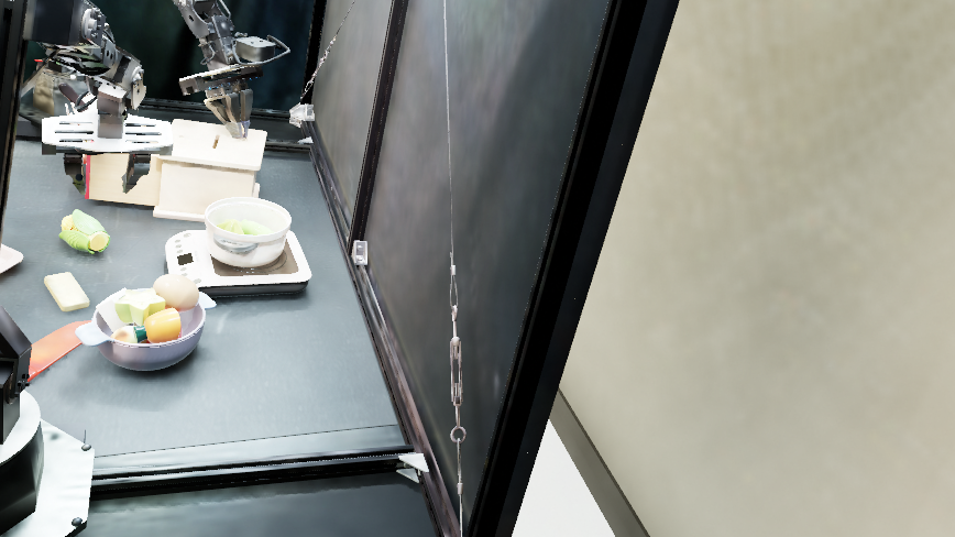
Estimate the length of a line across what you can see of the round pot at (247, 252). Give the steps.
Actual size: about 11.0 cm
Edges: (206, 232), (287, 232)
Size in the image = 287 - 206 = 81 px
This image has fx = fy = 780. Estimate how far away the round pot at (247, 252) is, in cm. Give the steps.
Depth = focal length * actual size / size in the image = 780 * 11.0 / 81 = 105.9 cm
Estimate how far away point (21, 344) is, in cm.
62.8
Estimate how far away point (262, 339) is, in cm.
102.2
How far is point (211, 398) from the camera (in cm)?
90.2
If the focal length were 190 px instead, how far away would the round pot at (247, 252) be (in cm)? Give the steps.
Depth = focal length * actual size / size in the image = 190 * 11.0 / 81 = 25.8 cm
